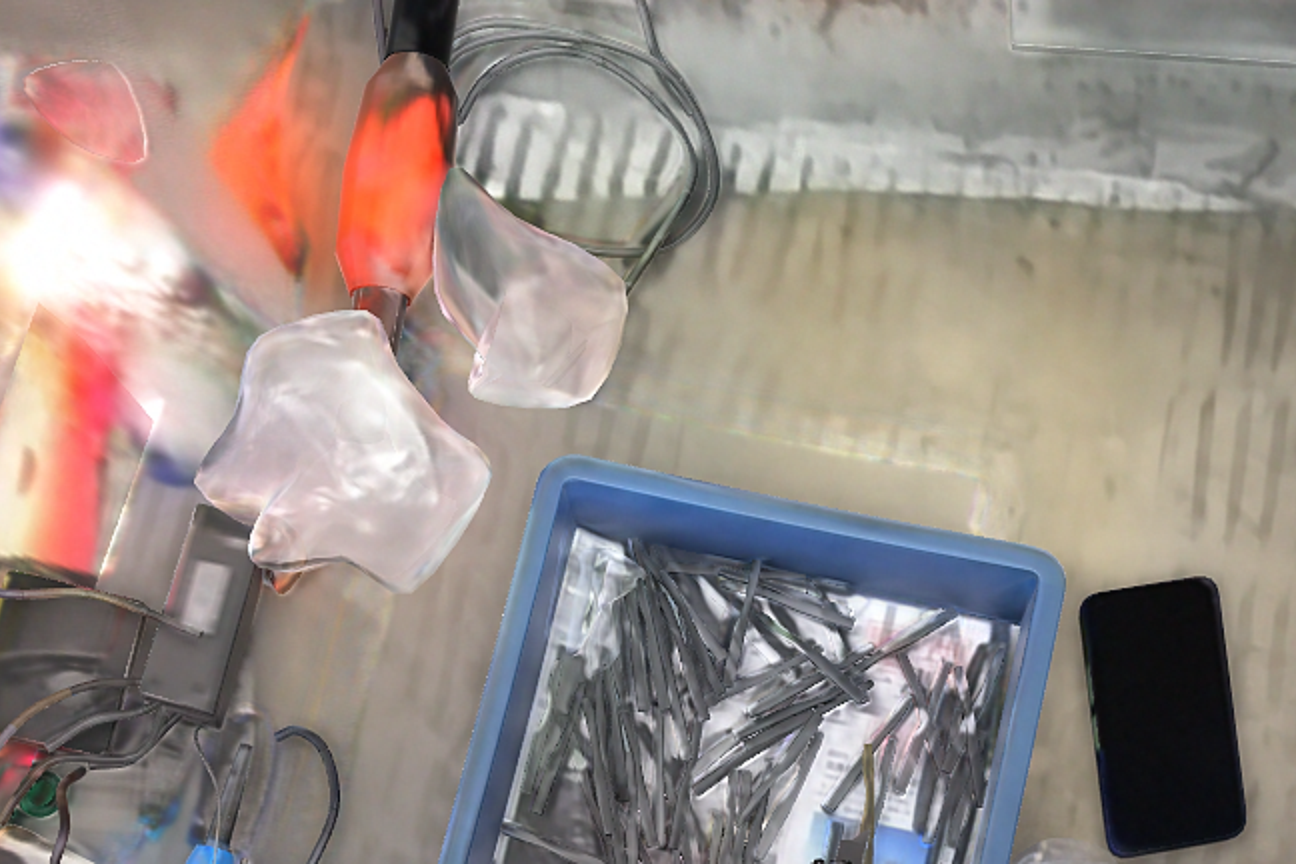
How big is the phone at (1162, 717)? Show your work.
Actual size ≈ 15.0 cm
Edges: (1145, 584), (1179, 849)
Size in pixels = sqrt((1179 - 1145)^2 + (849 - 584)^2) = 267 px
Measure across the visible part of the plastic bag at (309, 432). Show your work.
Actual size ≈ 16.5 cm
Edges: (246, 352), (425, 579)
Size in pixels = sqrt((425 - 246)^2 + (579 - 352)^2) = 289 px
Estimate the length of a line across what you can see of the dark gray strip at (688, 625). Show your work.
Actual size ≈ 7.8 cm
Edges: (662, 570), (721, 694)
Size in pixels = sqrt((721 - 662)^2 + (694 - 570)^2) = 137 px
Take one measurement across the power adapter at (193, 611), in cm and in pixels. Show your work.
Actual size ≈ 4.9 cm
Edges: (164, 602), (249, 628)
Size in pixels = sqrt((249 - 164)^2 + (628 - 602)^2) = 89 px
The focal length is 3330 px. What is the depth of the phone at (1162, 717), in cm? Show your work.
Distance = focal length * actual size / size in pixels = 3330 * 15.0 / 267 = 187.1 cm
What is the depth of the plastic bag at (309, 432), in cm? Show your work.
Distance = focal length * actual size / size in pixels = 3330 * 16.5 / 289 = 190.1 cm
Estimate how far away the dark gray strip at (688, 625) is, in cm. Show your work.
Distance = focal length * actual size / size in pixels = 3330 * 7.8 / 137 = 189.6 cm
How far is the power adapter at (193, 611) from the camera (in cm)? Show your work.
Distance = focal length * actual size / size in pixels = 3330 * 4.9 / 89 = 183.3 cm
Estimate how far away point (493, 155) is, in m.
1.96
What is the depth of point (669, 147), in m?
1.96
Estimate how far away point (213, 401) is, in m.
1.92
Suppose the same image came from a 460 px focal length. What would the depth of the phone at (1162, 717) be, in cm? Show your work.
Distance = focal length * actual size / size in pixels = 460 * 15.0 / 267 = 25.8 cm
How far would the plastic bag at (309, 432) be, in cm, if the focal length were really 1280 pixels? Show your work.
Distance = focal length * actual size / size in pixels = 1280 * 16.5 / 289 = 73.1 cm
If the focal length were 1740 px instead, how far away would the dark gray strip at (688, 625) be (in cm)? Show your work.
Distance = focal length * actual size / size in pixels = 1740 * 7.8 / 137 = 99.1 cm
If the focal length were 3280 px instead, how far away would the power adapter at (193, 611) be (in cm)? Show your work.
Distance = focal length * actual size / size in pixels = 3280 * 4.9 / 89 = 180.6 cm
